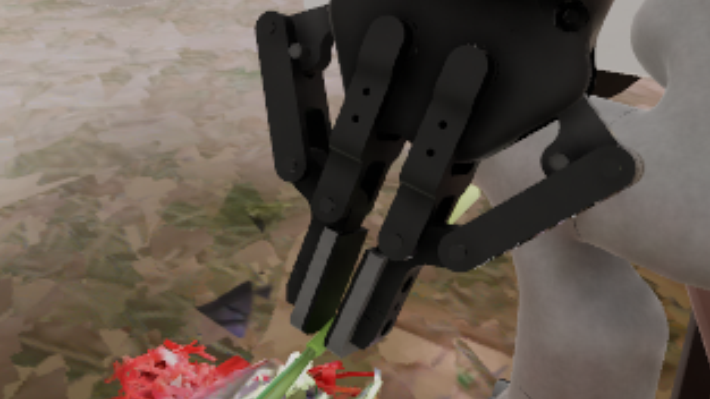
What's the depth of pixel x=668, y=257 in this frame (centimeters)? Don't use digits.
Fifty-six centimetres.
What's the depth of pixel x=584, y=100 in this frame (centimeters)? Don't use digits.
Twenty-three centimetres.
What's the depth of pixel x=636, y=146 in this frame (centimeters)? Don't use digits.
Fifty-seven centimetres.
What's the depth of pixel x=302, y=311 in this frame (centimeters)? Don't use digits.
Twenty-six centimetres.
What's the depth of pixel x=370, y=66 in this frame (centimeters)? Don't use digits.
Twenty-four centimetres.
